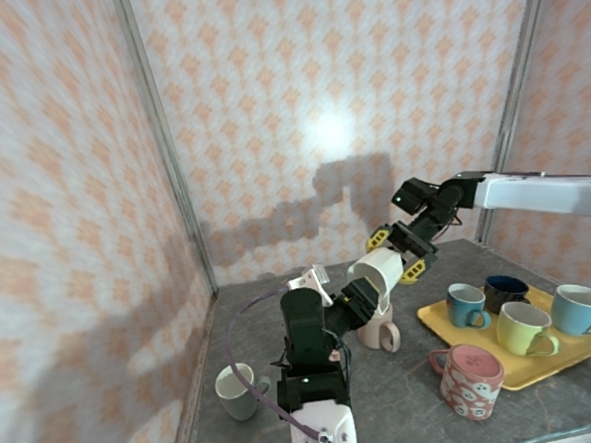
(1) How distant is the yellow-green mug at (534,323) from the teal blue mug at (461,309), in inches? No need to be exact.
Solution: 6 inches
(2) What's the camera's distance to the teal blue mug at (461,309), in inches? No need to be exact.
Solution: 25 inches
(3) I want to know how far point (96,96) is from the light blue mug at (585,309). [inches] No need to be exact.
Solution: 46 inches
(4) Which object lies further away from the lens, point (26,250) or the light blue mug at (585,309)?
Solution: The light blue mug at (585,309)
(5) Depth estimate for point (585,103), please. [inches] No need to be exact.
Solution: 31 inches
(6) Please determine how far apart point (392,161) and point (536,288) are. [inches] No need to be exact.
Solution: 24 inches
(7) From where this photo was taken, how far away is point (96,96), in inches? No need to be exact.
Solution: 20 inches
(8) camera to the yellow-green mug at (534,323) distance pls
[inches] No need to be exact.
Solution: 23 inches
